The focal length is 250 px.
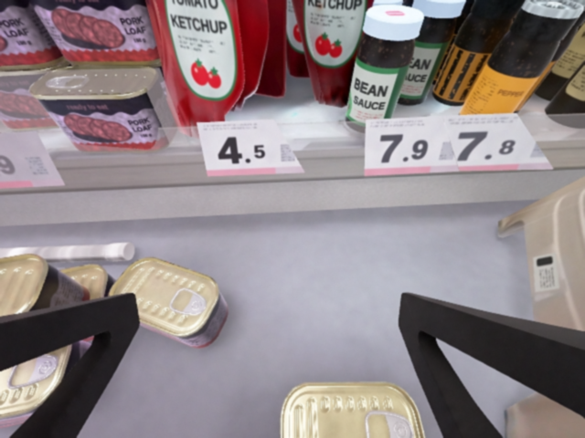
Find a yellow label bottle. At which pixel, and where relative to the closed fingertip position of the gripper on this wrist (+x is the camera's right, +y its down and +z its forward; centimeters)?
(508, 90), offset (21.1, -15.4, 14.2)

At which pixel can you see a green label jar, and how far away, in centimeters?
(388, 68), 21.9 centimeters

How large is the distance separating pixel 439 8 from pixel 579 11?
10.0 centimetres

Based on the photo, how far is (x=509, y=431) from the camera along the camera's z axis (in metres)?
0.216

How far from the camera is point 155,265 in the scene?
0.255 metres

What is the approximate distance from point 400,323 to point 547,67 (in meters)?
0.330

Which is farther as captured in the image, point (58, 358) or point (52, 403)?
point (58, 358)

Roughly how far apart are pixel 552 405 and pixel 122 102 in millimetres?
412

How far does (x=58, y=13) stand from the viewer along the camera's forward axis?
20.4 cm

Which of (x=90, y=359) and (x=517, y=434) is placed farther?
(x=517, y=434)

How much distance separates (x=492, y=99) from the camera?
249mm

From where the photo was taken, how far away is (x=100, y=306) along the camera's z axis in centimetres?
7.7

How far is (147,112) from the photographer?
0.223 meters

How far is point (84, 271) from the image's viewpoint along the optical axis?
0.251 meters

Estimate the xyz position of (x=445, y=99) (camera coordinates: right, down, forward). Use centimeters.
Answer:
(18.4, -14.4, 30.6)

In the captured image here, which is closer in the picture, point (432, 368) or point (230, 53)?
point (432, 368)

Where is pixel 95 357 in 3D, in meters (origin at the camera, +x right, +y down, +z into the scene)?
(-0.060, 0.042, 0.078)

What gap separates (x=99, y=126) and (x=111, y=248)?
146 millimetres

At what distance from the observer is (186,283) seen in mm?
244
